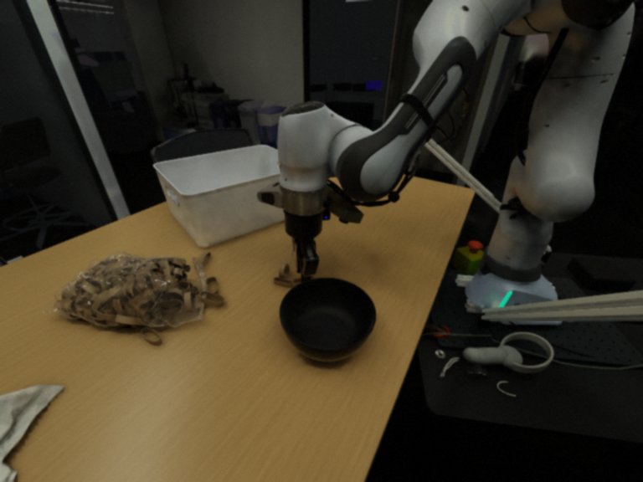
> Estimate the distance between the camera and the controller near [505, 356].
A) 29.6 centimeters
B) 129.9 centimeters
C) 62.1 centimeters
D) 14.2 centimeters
C)
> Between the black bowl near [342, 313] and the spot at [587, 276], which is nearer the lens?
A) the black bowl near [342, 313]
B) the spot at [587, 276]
A)
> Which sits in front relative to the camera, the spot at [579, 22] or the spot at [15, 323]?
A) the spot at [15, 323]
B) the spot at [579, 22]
B)
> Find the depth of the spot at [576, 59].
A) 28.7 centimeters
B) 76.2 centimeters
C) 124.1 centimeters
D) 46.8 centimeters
D)
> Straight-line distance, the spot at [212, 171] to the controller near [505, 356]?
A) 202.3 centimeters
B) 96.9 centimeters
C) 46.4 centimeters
B)
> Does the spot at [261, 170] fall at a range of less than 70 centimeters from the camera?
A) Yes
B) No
B)
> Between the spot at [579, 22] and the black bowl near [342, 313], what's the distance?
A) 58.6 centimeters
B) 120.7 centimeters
A)
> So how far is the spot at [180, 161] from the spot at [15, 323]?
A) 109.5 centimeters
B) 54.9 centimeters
B)
